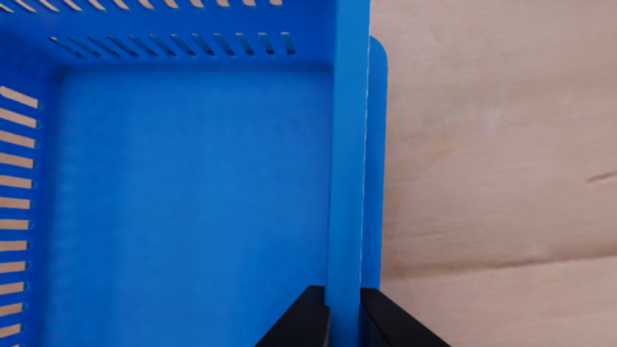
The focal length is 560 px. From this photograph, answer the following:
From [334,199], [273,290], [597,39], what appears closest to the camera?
[334,199]

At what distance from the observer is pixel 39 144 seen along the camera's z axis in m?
0.170

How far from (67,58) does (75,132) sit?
0.074 ft

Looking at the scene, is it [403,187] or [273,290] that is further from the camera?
[403,187]

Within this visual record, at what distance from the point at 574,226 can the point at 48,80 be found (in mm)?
196

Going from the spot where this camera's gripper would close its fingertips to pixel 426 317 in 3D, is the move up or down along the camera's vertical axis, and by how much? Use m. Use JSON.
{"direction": "down", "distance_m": 0.031}

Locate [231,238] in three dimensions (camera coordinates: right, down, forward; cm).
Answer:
(-2.2, 1.9, 16.2)

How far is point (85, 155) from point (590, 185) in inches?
7.30

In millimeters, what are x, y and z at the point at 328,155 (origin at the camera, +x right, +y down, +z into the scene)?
(6, -5, 158)

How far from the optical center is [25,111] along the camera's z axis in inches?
6.46

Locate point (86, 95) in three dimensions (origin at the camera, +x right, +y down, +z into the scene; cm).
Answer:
(-6.9, -2.4, 17.4)

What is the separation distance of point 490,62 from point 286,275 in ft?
0.430

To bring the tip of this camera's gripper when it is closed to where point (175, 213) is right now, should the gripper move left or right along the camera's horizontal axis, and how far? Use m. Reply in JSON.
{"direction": "left", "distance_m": 0.046}

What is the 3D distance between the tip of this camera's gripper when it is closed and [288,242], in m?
0.049

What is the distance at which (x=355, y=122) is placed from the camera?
98 mm

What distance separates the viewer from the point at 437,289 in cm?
22.7

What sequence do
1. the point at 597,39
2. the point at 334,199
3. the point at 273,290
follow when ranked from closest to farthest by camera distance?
the point at 334,199 → the point at 273,290 → the point at 597,39

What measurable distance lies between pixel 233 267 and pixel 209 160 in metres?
0.032

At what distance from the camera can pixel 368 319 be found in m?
0.093

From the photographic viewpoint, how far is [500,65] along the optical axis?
0.750ft

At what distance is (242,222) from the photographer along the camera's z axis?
6.35 inches

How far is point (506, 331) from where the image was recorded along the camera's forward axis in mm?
221

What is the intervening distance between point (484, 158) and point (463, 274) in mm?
48

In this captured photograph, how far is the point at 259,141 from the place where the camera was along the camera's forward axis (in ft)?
0.532

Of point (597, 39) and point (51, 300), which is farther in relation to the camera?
point (597, 39)

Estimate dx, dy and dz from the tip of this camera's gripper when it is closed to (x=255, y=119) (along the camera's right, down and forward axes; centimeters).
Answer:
(-2.2, -4.4, 5.2)

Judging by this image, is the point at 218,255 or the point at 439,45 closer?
the point at 218,255
